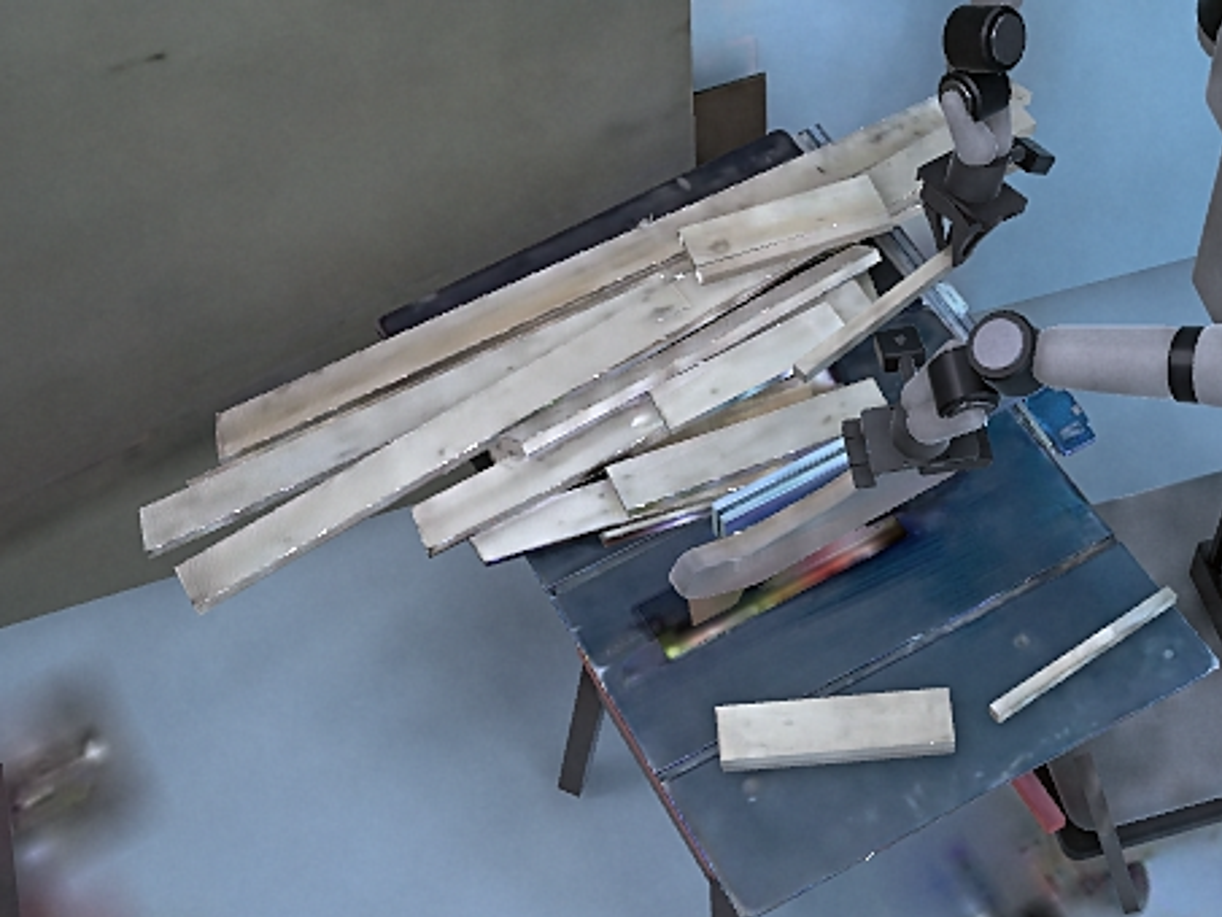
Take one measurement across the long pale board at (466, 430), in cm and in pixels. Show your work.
True span ≈ 72.7 cm
Endpoints: (186, 591), (736, 275)
Span in pixels = √((736 - 186)² + (591 - 275)²) = 634 px
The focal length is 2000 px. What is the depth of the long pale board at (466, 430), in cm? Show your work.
Depth = focal length × true span / span in pixels = 2000 × 72.7 / 634 = 229.3 cm
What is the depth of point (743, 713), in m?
2.08
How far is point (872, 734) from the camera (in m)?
2.06
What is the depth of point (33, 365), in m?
2.64
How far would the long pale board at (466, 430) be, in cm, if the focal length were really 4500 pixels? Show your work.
Depth = focal length × true span / span in pixels = 4500 × 72.7 / 634 = 516.0 cm
